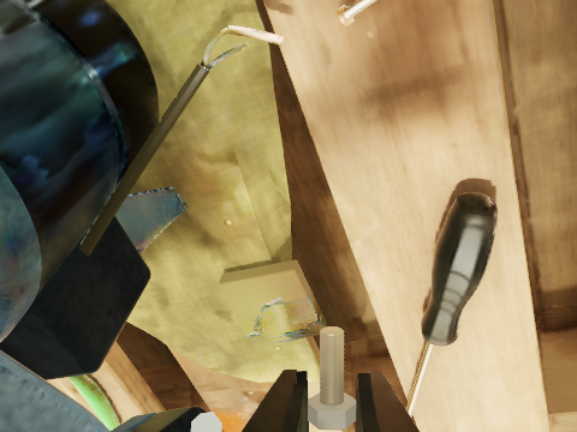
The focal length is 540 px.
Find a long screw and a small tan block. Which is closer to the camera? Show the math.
Long screw: pixel (348, 12), depth: about 23.0 cm
Small tan block: pixel (255, 305), depth: about 32.5 cm
Compare the depths: 23.0 < 32.5
Closer to the camera: long screw
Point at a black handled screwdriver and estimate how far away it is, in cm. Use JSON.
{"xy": [464, 261], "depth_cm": 27.5}
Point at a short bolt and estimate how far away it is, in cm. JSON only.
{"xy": [343, 406], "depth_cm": 10.8}
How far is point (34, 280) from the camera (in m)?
0.179
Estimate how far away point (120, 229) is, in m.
0.251
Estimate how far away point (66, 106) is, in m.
0.192
